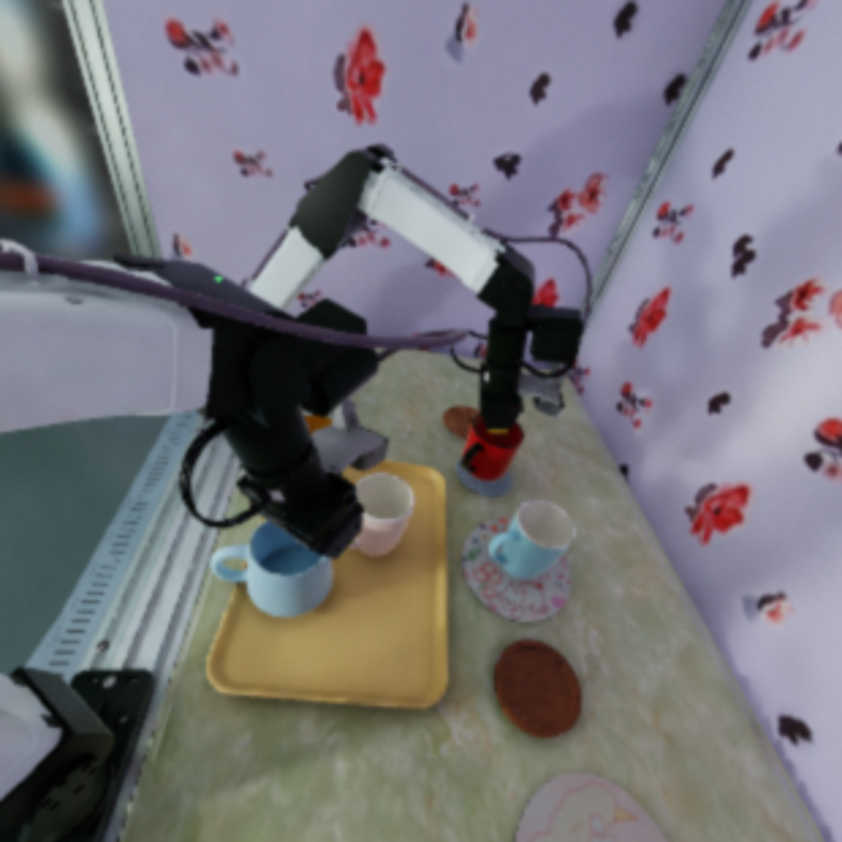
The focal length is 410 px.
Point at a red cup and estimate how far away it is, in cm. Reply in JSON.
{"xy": [479, 444], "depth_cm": 65.1}
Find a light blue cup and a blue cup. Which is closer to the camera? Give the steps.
Light blue cup: pixel (544, 539), depth ≈ 62.2 cm
Blue cup: pixel (281, 593), depth ≈ 46.1 cm
Compare the depths: 46.1 < 62.2
Closer to the camera: blue cup
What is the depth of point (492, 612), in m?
0.570
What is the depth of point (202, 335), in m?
0.188
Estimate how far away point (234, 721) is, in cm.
42.4
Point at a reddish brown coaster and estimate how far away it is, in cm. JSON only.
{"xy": [552, 712], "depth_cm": 48.6}
